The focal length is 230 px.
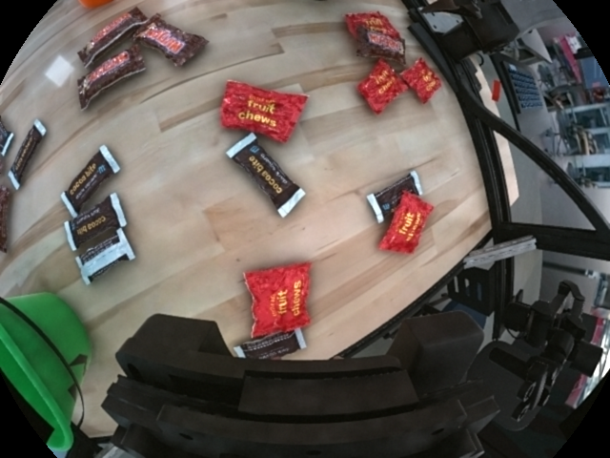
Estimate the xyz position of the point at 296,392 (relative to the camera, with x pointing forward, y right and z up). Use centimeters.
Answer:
(3.1, -0.1, -2.7)

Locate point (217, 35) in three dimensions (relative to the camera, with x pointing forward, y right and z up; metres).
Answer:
(0.188, -0.100, 0.221)

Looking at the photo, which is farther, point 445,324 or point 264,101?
point 264,101

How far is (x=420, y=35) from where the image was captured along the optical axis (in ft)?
0.844

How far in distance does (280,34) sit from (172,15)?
0.469 ft

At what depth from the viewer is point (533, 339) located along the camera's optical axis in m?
0.279

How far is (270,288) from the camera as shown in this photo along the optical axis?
0.712 feet

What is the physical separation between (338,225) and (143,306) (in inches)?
9.04

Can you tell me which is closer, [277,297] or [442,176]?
[277,297]

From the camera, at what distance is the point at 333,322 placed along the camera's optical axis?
0.259 meters

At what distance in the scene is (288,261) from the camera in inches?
9.29

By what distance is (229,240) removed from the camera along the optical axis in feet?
0.710

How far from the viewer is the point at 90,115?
154mm

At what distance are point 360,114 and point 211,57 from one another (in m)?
0.184

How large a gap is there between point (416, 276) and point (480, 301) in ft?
0.941

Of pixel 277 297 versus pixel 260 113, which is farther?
pixel 277 297

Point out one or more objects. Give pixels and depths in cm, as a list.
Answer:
- brown candy bar (163, 40): 15.5 cm
- dark candy bar (294, 343): 23.3 cm
- red candy bag (397, 239): 25.8 cm

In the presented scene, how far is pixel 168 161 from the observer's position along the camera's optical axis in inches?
7.54
